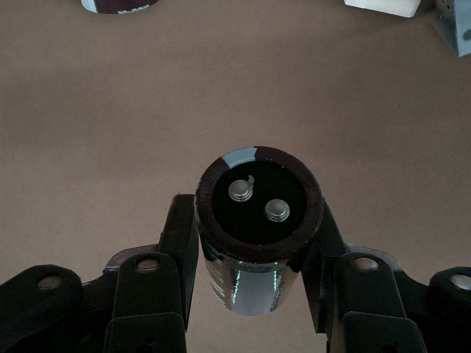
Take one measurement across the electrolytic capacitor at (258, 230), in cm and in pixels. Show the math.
Real span: about 2.9 cm
Opposite edges: (194, 203), (308, 252)
Span in the image = sqrt((308 - 194)^2 + (252 - 203)^2) = 124 px
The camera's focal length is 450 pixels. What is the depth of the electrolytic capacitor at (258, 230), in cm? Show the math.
Distance = focal length * real span / span in the image = 450 * 2.9 / 124 = 10.5 cm
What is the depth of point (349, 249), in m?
0.11
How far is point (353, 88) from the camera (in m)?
0.21
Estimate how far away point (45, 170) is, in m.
0.25
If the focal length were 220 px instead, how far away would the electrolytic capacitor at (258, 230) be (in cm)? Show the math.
Distance = focal length * real span / span in the image = 220 * 2.9 / 124 = 5.1 cm
